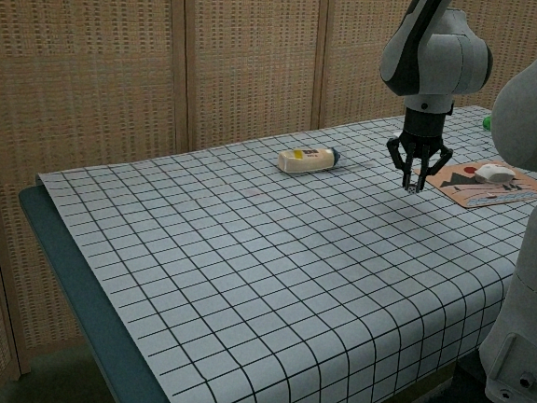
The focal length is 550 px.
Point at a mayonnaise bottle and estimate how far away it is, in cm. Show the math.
Pixel: (323, 159)
Opposite edges: (277, 160), (333, 160)
Size in the image = 333 − 277 = 56 px
Physical size ≈ 12.7 cm
Distance from the camera = focal length × physical size ÷ size in the image = 550 × 12.7 ÷ 56 = 124.7 cm
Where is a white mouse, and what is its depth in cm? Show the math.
Pixel: (488, 172)
Opposite edges: (474, 174), (515, 174)
Size in the image = 515 − 474 = 41 px
Physical size ≈ 9.7 cm
Distance from the camera = focal length × physical size ÷ size in the image = 550 × 9.7 ÷ 41 = 130.1 cm
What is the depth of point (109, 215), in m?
1.011
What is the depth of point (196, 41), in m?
1.482
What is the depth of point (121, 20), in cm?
136.0
